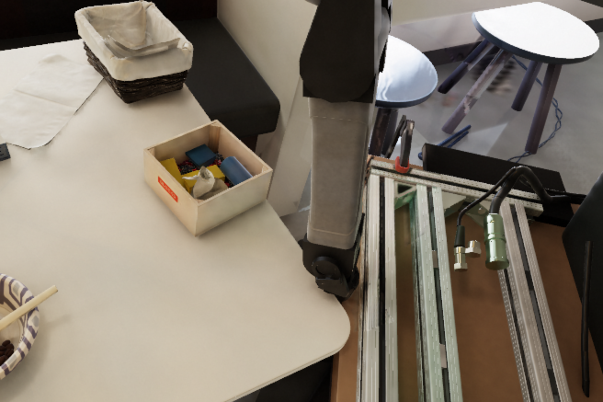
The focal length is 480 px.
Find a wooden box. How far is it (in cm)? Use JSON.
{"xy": [176, 146], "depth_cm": 71.3}
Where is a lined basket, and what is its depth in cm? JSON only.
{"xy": [161, 75], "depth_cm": 81.9}
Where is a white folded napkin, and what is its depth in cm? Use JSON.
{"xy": [21, 123], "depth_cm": 77.1}
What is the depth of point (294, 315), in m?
0.611
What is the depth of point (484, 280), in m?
0.700
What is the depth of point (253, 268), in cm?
64.9
